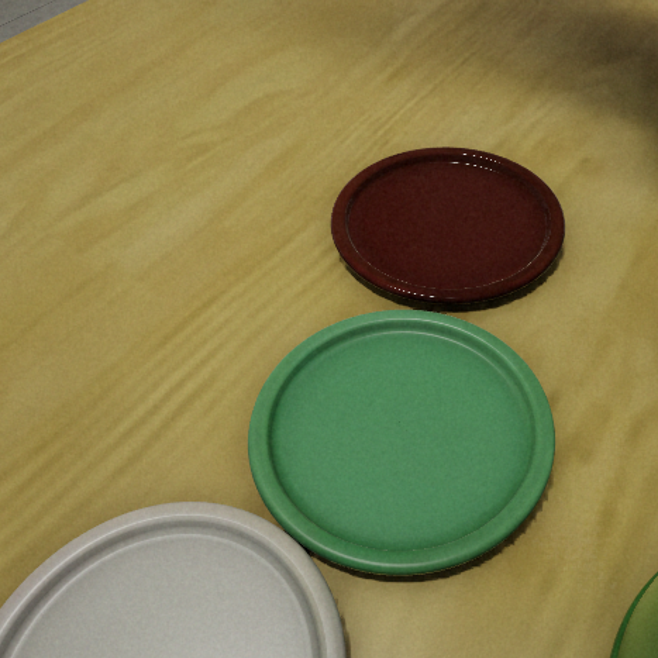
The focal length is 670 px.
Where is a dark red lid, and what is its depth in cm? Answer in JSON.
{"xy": [476, 254], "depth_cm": 24.1}
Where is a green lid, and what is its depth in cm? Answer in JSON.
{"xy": [382, 474], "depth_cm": 18.5}
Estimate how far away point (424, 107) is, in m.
0.309
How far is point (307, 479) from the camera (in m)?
0.184
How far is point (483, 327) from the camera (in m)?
0.222
